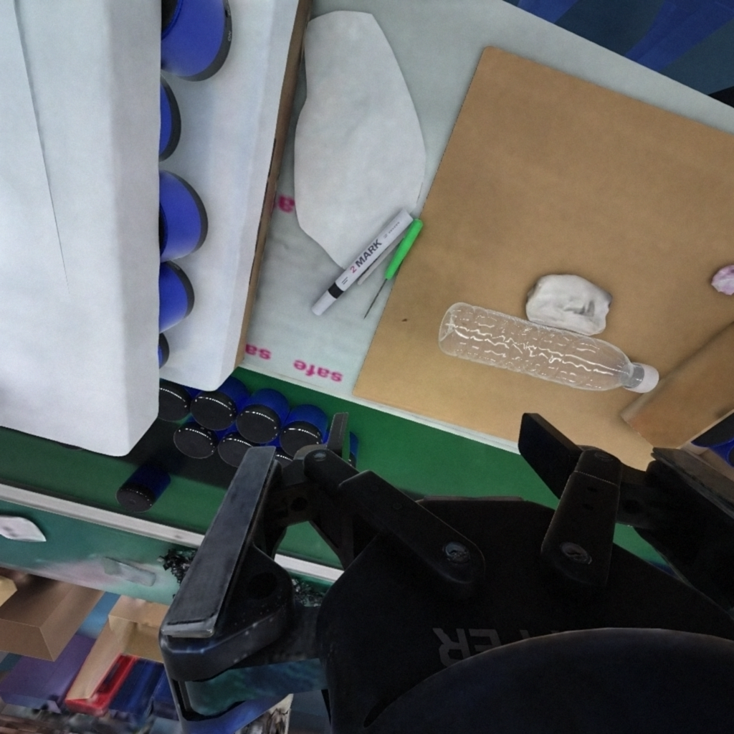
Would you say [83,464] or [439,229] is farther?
[83,464]

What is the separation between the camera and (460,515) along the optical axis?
0.09m

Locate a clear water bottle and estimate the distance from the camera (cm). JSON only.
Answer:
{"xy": [497, 333], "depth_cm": 31.0}

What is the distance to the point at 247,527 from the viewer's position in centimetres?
7.4

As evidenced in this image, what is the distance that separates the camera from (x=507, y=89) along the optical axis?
263mm

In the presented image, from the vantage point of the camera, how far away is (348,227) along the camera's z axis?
1.051ft

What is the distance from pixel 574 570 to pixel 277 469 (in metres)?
0.08

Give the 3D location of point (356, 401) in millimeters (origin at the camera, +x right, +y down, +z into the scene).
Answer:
(-14, 47, 429)

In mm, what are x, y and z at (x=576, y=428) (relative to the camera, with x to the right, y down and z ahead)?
(287, 84, 424)

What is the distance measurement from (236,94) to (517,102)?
230mm

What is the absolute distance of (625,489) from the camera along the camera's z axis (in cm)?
10.3

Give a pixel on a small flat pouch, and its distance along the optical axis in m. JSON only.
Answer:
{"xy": [142, 575], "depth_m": 0.690}

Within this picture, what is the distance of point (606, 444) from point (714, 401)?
135 millimetres

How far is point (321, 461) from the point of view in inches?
4.19

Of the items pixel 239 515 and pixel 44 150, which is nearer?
pixel 239 515

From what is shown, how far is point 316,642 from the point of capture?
0.198 ft

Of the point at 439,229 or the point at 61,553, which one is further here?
the point at 61,553

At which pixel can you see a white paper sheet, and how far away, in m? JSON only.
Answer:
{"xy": [349, 93], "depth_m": 0.269}

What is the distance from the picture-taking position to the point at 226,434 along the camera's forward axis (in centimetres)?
43.6

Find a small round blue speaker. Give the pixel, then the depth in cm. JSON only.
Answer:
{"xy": [189, 226], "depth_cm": 21.0}

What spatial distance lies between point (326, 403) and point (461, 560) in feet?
1.30
